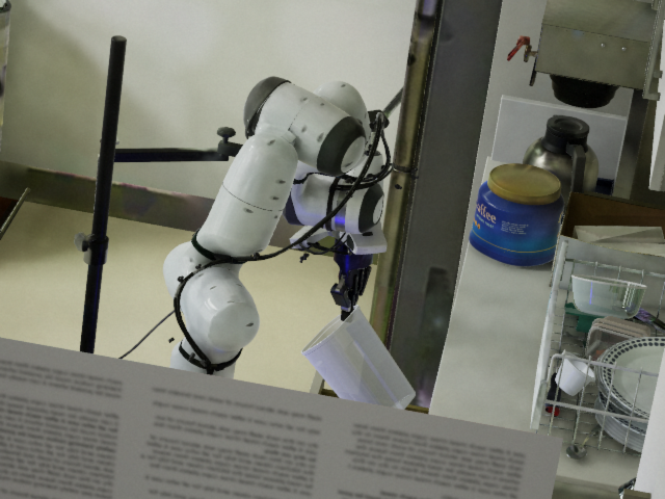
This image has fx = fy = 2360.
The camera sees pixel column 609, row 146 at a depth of 5.12 metres.
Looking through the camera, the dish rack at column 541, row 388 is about 4.10 metres away.
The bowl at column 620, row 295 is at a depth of 4.46 metres.
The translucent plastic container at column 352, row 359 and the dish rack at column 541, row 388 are 0.42 metres apart.
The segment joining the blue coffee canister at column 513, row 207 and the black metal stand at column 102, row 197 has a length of 0.94 metres.
